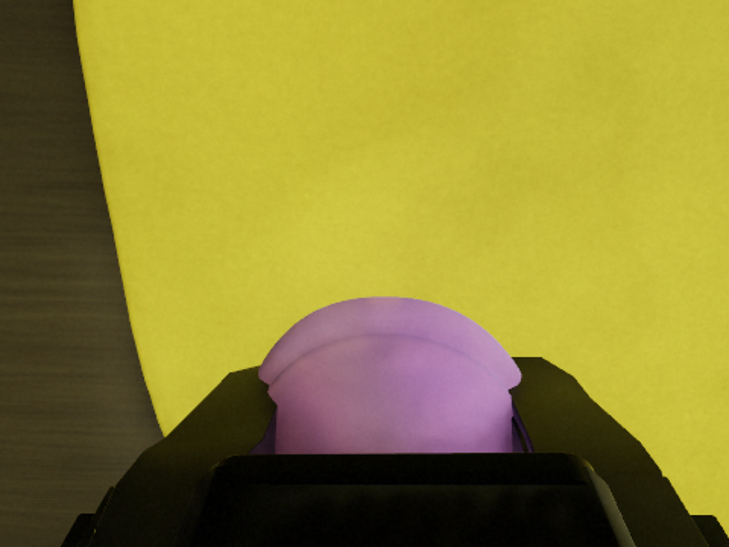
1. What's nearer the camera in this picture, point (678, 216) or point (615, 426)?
Point (615, 426)
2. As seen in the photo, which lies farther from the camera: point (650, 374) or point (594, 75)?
Point (650, 374)
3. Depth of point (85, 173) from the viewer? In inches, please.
6.4 in
